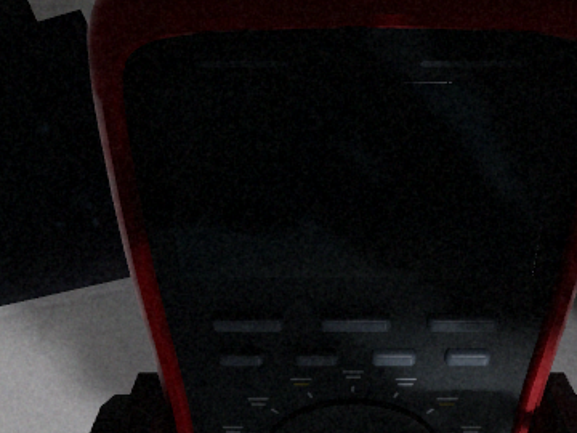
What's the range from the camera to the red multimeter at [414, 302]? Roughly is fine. 17 cm.
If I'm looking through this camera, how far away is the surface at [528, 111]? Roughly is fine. 15 cm.
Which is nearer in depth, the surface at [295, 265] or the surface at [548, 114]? The surface at [548, 114].
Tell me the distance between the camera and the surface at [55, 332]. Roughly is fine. 45 cm.
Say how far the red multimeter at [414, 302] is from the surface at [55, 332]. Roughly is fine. 32 cm.
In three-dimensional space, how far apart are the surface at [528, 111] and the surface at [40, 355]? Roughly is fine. 37 cm.
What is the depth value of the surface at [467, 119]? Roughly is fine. 15 cm.
